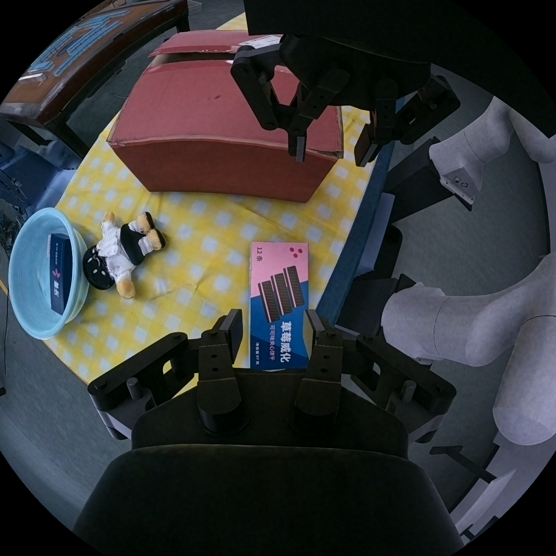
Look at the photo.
Operator: Which way is the spot at pixel 243,136 from the fingertips, left or right, and how far?
Robot: 4 cm left
Operator: Which way is the spot at pixel 302,176 from the fingertips, left or right, and how far?
Robot: 4 cm right
Operator: Which way is the spot at pixel 114,232 from the fingertips, left or right, and how far?
Robot: 29 cm left
Operator: Tell me whether the jaws would still fall short of the spot at pixel 302,176 once pushed 13 cm along their axis.
Robot: yep
Operator: Along the approach direction, how far must the gripper still advance to reach the spot at pixel 114,232?
Robot: 20 cm
